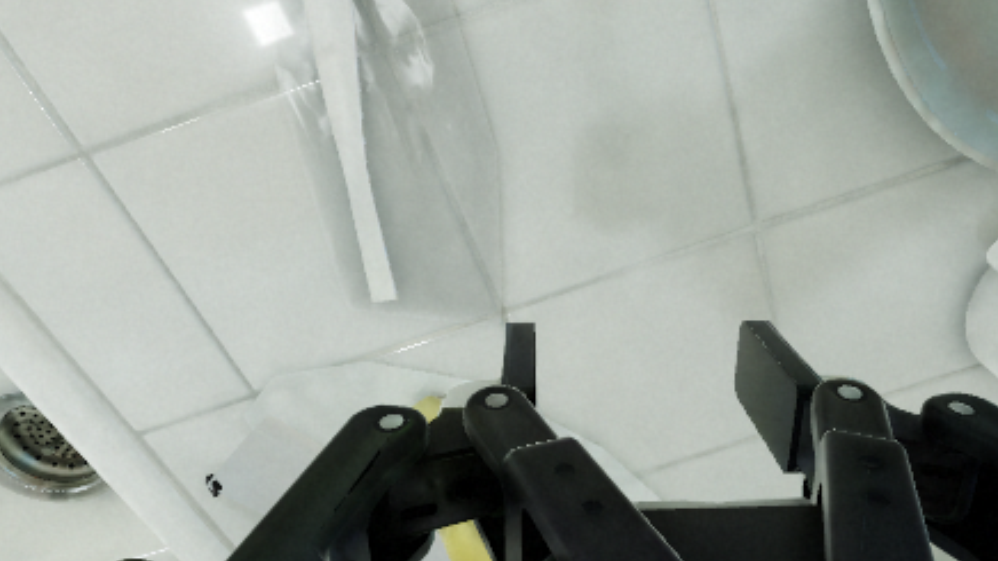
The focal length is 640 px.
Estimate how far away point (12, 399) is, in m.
0.499
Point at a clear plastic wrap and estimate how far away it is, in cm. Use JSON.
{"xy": [420, 214], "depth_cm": 24.3}
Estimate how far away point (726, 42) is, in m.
0.230
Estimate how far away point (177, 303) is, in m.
0.252
